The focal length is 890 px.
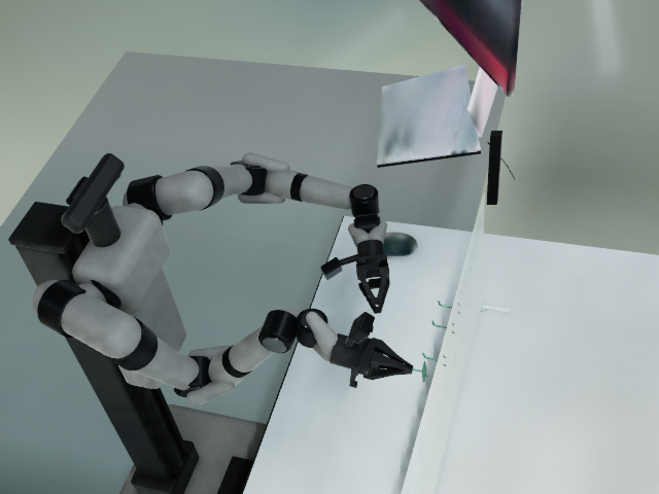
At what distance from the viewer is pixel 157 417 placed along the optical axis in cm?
223.6

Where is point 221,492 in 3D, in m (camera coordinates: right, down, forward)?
(-0.296, 0.675, 2.447)

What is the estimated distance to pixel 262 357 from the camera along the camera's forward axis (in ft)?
5.481

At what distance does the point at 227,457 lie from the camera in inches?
99.50

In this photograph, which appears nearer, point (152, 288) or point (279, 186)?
point (152, 288)

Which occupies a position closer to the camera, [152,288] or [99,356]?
[152,288]

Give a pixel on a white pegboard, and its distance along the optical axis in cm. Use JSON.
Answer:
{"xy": [420, 472], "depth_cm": 157.1}

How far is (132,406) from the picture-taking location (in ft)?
6.983

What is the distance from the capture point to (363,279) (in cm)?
184.7

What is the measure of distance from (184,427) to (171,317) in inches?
29.89

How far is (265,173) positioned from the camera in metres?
2.042

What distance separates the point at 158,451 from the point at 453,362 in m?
0.912

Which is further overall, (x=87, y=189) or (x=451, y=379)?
(x=451, y=379)

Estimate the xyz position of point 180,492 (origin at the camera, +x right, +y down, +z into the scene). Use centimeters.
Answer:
(-40.7, 67.2, 243.7)

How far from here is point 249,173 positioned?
201.6 cm

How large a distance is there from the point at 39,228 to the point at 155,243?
0.226 m

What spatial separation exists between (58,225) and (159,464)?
86.0 cm

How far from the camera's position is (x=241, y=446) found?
8.357ft
